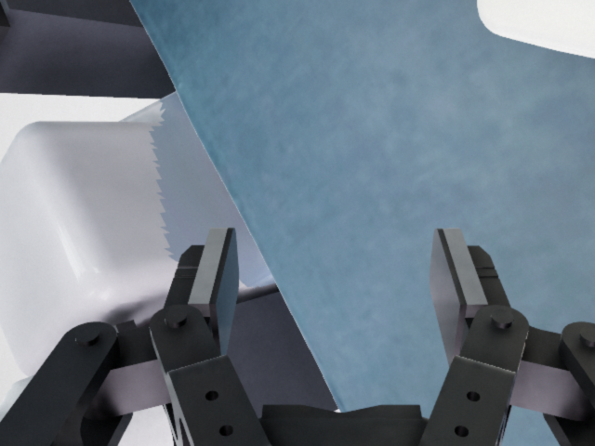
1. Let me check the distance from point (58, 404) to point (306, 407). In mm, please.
about 48 millimeters
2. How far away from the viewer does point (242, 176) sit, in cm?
about 49 centimeters
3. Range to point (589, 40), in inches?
about 9 inches
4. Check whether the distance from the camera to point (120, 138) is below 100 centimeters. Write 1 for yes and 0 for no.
1
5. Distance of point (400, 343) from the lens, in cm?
about 42 centimeters
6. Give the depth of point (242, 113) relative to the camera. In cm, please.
about 48 centimeters
